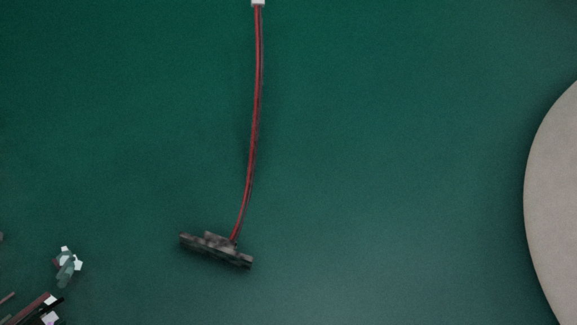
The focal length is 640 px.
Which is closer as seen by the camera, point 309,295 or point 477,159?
point 309,295

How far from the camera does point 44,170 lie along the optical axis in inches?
7.55

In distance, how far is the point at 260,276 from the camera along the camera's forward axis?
0.187 meters

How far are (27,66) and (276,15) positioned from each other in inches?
3.34

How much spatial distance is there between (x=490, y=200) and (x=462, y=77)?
4.6 centimetres

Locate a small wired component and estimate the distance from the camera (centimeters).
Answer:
(214, 247), 17.8 centimeters

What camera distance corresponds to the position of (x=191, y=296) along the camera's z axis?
0.182 meters

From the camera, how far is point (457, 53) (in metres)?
0.227

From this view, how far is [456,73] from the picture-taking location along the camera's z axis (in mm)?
223

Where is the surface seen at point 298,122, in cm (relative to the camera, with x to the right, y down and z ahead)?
(0.3, -1.3, 20.8)

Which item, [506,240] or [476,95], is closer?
[506,240]

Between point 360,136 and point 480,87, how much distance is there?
49 mm

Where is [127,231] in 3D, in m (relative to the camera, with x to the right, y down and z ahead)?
(-0.047, 0.020, 0.187)

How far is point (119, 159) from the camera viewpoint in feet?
0.643

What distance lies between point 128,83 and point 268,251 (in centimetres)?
7.2

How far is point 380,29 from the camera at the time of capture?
0.745ft

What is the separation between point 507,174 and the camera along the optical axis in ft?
0.688
